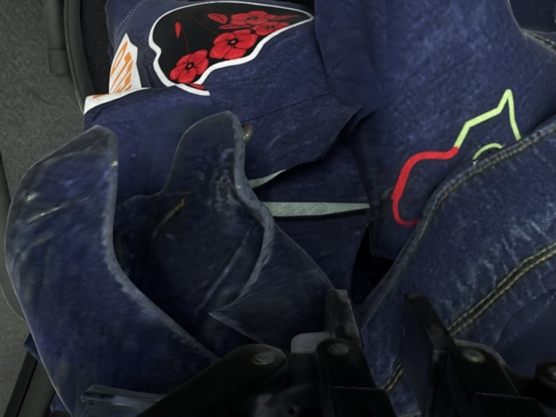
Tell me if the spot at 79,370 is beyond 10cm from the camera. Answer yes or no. Yes.
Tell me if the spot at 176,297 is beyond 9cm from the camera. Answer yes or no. Yes.
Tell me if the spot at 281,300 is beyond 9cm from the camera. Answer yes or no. Yes.
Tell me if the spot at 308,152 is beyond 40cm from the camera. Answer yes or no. No.
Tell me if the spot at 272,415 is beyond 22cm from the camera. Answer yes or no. No.
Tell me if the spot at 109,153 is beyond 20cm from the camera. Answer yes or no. No.
